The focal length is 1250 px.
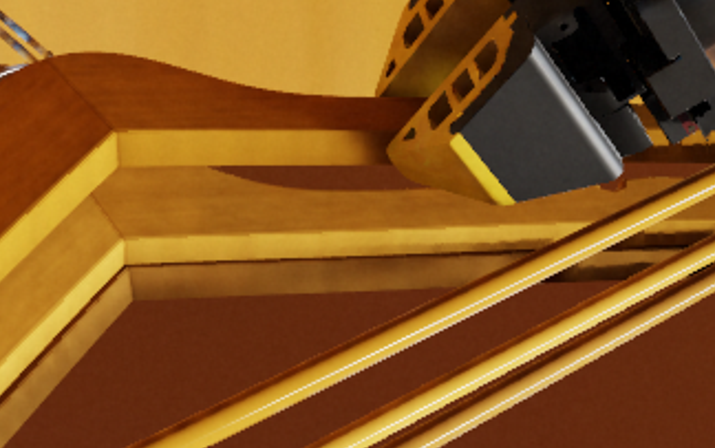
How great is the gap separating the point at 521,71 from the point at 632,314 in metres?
0.119

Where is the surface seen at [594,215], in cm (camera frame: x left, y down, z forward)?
(-8.5, -0.3, 45.2)

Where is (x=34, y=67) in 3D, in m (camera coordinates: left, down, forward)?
(0.107, -0.052, 0.408)

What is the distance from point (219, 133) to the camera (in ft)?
1.284

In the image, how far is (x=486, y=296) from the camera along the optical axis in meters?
0.359

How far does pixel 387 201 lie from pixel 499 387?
3.15 inches

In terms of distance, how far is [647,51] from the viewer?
362mm

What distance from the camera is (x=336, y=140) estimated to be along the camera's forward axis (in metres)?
0.400

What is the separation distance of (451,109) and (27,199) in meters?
0.133

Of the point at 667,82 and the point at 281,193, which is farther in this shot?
the point at 281,193

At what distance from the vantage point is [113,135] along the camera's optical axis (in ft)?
1.260

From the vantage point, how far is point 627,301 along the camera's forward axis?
1.407 feet

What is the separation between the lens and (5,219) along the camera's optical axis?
35.2cm

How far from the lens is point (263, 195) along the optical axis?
442mm

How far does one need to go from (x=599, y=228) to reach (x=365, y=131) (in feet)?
0.260

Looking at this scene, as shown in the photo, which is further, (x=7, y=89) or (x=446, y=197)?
(x=446, y=197)

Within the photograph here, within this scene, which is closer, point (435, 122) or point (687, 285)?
point (435, 122)

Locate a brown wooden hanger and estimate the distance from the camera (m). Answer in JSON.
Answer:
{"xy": [120, 115], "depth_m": 0.391}
